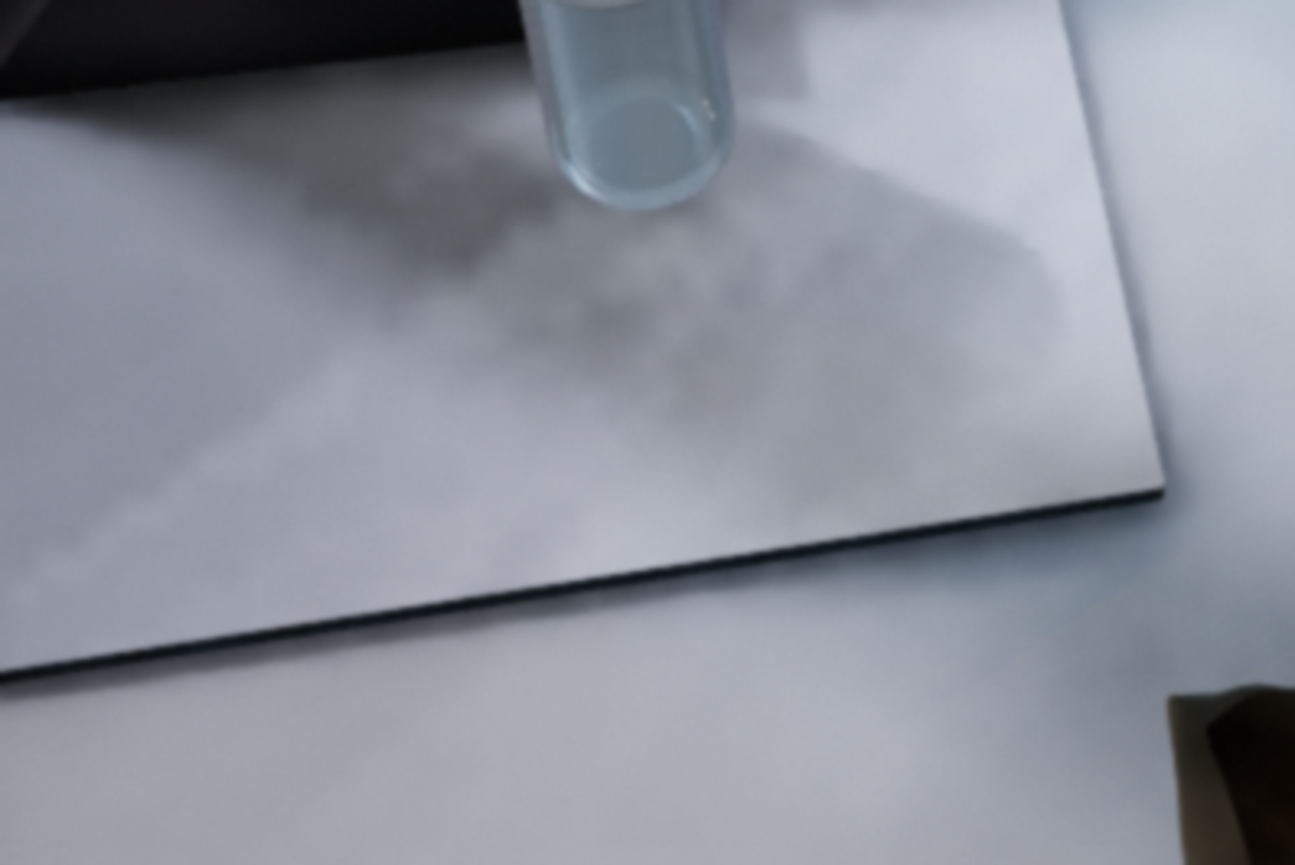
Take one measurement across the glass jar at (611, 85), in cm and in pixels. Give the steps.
True span ≈ 4.2 cm
Edge pixels: (538, 97), (726, 68)
Span in pixels = √((726 − 538)² + (97 − 68)²) = 190 px
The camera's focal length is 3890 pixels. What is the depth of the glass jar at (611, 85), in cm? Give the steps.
Depth = focal length × true span / span in pixels = 3890 × 4.2 / 190 = 86.0 cm
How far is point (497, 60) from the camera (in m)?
0.91
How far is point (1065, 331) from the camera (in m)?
0.86
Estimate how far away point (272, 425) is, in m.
0.85
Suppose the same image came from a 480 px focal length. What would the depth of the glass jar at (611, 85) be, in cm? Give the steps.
Depth = focal length × true span / span in pixels = 480 × 4.2 / 190 = 10.6 cm
